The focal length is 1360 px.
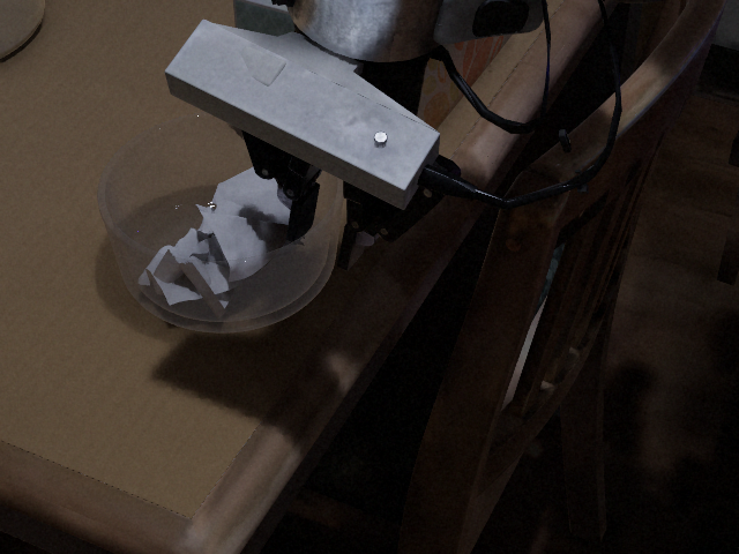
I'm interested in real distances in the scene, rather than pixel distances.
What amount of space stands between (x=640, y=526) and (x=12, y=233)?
3.361ft

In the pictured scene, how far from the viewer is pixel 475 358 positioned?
34.93 inches

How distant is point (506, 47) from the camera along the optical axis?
1.070m

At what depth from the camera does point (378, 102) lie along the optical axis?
64.5 centimetres

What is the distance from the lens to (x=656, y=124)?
0.887m

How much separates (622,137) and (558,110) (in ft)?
2.524

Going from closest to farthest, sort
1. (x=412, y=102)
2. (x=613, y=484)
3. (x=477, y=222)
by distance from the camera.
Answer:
(x=412, y=102) < (x=477, y=222) < (x=613, y=484)

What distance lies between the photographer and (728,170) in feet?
7.237

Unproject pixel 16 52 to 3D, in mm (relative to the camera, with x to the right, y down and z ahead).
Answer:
(-275, -175, 1065)

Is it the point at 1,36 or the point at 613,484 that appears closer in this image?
the point at 1,36

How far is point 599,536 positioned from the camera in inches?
65.29

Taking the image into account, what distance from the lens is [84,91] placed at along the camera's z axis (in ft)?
3.368

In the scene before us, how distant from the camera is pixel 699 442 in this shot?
1786 millimetres

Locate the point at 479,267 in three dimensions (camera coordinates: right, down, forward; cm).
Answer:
(10.7, -1.0, 132.2)

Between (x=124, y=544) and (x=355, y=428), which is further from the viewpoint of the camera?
(x=355, y=428)

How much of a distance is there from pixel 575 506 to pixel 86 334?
36.80 inches

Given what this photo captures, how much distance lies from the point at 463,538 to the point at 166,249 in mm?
354

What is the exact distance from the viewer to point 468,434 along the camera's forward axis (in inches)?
36.99

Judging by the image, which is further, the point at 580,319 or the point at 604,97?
the point at 604,97

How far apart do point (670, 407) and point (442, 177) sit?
126.9 cm

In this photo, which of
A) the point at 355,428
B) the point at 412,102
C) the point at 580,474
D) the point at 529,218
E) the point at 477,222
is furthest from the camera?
the point at 580,474

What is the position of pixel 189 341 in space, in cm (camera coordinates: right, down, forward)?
(-11.0, 3.9, 83.4)

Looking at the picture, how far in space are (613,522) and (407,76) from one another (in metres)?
1.111
